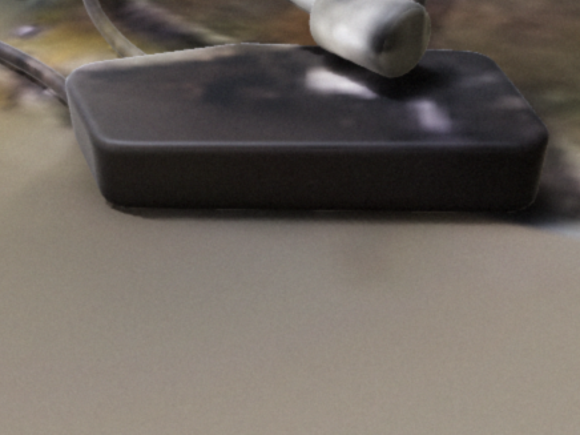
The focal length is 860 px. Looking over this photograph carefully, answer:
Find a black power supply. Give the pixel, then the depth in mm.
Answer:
(373, 113), 270 mm

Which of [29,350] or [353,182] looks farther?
[353,182]

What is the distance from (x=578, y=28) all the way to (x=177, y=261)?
0.710ft

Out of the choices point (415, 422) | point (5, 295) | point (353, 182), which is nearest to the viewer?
point (415, 422)

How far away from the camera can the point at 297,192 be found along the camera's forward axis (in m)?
0.27

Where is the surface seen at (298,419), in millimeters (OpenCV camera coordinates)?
(2, 48, 203)

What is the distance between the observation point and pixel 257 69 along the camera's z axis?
0.30 metres

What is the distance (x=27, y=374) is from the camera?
215 millimetres

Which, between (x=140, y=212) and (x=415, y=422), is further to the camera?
(x=140, y=212)

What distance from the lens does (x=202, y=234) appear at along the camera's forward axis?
10.34 inches

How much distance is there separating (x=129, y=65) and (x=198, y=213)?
0.07 m

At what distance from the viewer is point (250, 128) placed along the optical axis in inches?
10.41

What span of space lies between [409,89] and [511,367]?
10.3 cm

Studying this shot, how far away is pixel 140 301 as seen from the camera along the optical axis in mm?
238

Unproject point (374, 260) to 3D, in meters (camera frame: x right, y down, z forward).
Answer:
(0.024, 0.012, 0.252)

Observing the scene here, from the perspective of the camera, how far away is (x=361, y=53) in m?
0.28

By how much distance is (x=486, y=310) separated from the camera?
0.23 meters

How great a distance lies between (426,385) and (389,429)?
1.7cm
